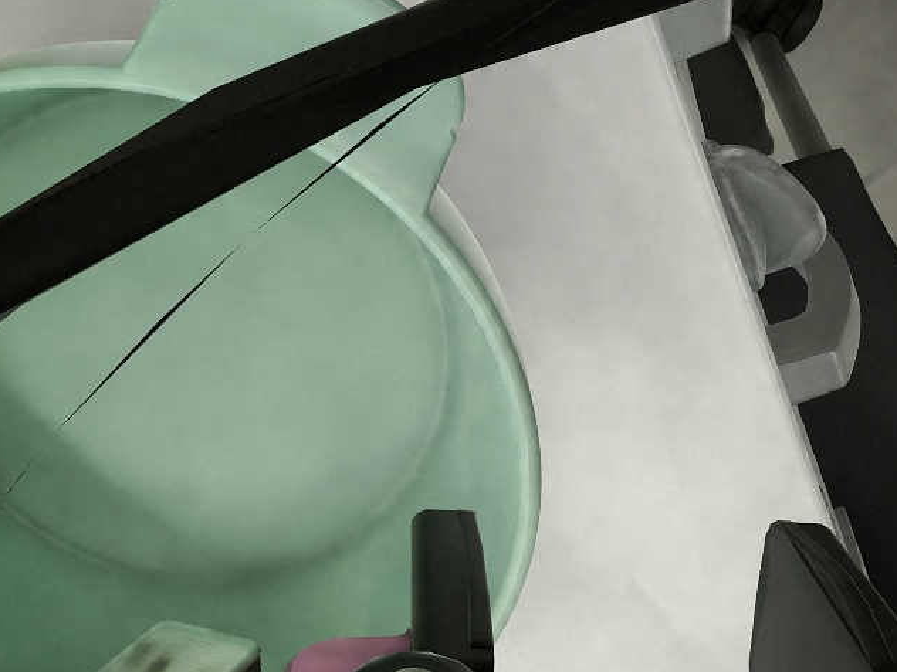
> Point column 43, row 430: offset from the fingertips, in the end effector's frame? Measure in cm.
left by 8.4; down by 1.2; forward by 8.2
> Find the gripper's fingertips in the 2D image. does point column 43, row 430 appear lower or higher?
higher
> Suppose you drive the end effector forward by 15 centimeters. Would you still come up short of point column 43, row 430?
nope
